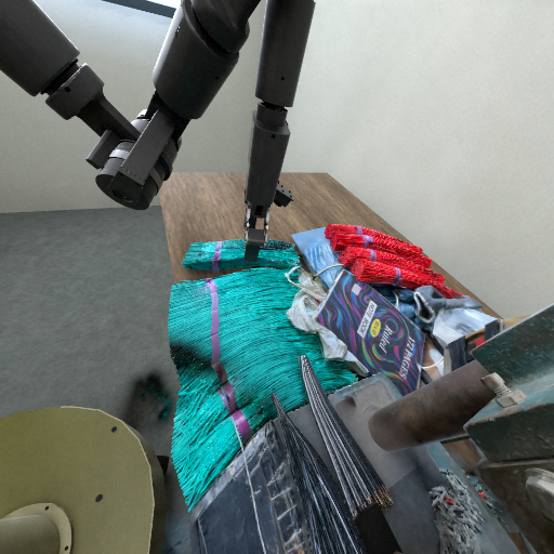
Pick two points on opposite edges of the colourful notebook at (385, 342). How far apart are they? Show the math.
Actual size ≈ 22.6 cm
Opposite edges: (330, 291), (418, 373)
Apparent size = √((418 − 330)² + (373 − 291)²) = 120 px
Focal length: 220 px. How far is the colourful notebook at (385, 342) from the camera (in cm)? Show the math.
Depth = focal length × actual size / apparent size = 220 × 22.6 / 120 = 41.4 cm
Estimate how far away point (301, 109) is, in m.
1.31
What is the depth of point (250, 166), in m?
0.29
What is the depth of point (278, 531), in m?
0.22
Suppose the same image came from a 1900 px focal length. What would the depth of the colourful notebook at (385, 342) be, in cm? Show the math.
Depth = focal length × actual size / apparent size = 1900 × 22.6 / 120 = 357.8 cm
